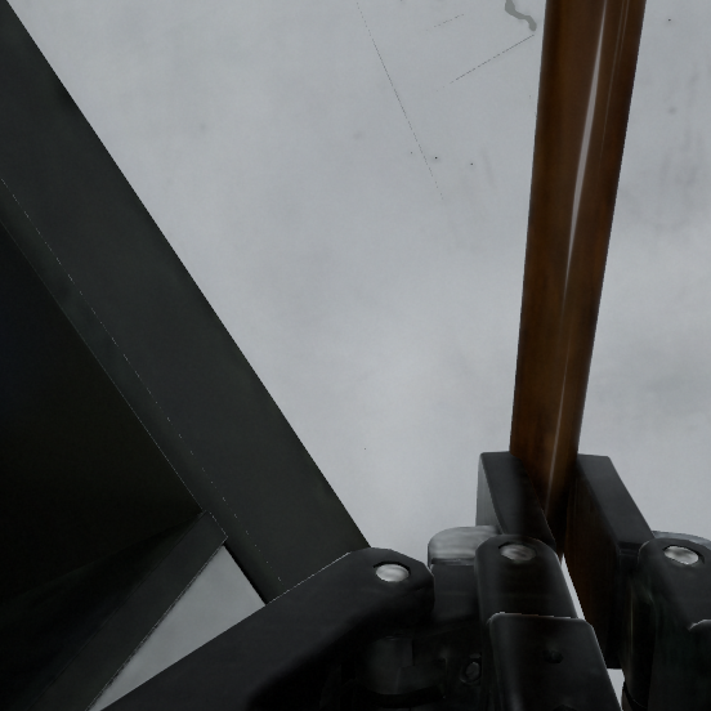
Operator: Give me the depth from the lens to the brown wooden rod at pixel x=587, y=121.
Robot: 13.5cm
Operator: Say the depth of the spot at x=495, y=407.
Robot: 34.0cm
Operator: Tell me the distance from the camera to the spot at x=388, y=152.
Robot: 31.3cm
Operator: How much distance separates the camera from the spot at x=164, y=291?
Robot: 34.7cm
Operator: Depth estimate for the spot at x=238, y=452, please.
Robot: 34.4cm
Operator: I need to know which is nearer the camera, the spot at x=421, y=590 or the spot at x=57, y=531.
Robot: the spot at x=421, y=590
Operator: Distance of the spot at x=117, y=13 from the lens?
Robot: 32.8cm
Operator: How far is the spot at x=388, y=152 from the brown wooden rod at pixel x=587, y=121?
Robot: 18.4cm
